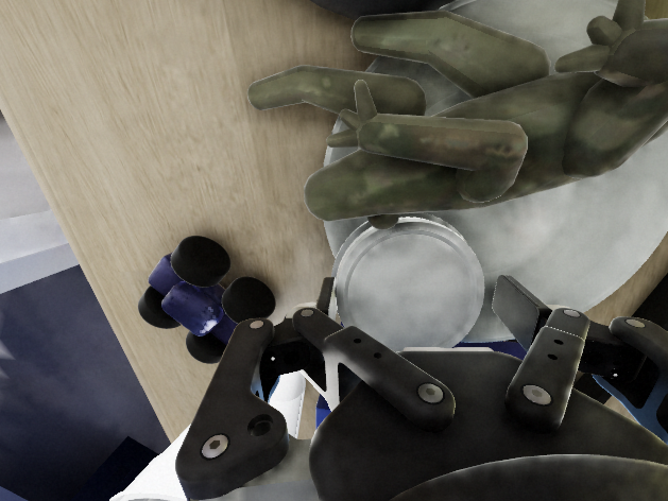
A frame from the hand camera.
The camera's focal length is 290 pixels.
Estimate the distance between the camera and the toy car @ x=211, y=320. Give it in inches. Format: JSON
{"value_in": 6.9}

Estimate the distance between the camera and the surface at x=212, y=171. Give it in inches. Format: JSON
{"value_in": 7.1}

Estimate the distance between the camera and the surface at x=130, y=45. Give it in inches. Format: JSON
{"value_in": 6.5}

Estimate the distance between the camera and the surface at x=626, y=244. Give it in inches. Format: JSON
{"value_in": 5.3}

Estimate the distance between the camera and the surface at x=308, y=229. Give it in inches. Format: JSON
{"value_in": 7.1}

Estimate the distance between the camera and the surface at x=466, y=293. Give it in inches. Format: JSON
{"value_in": 5.5}

